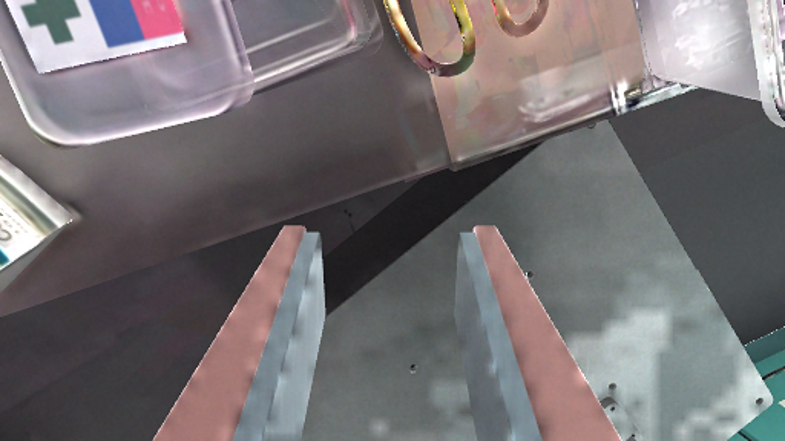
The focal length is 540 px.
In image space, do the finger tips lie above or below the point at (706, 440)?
above
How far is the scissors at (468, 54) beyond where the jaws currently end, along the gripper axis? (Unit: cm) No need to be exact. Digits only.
15
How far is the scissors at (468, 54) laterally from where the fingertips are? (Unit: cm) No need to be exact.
3 to the right
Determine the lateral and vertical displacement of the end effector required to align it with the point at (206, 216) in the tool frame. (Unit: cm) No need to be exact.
8 to the left, 4 down
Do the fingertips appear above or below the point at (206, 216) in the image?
below
